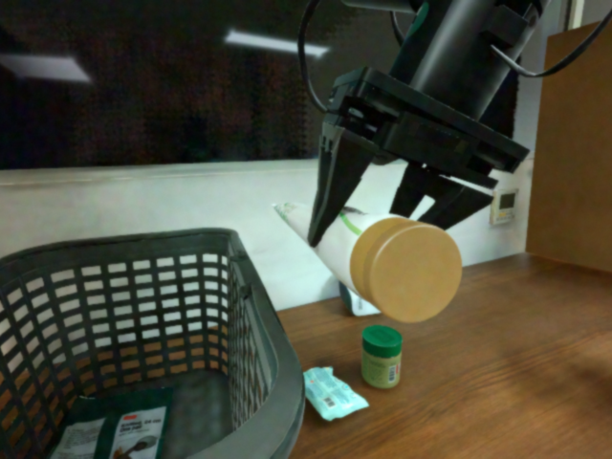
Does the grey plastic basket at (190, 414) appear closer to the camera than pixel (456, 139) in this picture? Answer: No.
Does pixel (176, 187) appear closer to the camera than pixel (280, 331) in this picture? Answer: No.
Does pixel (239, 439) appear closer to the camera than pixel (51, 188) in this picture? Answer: Yes.
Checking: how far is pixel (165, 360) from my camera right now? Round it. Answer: 48 cm.
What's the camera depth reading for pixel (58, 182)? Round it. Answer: 53 cm.
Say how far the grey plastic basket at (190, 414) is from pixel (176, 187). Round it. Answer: 42 cm.
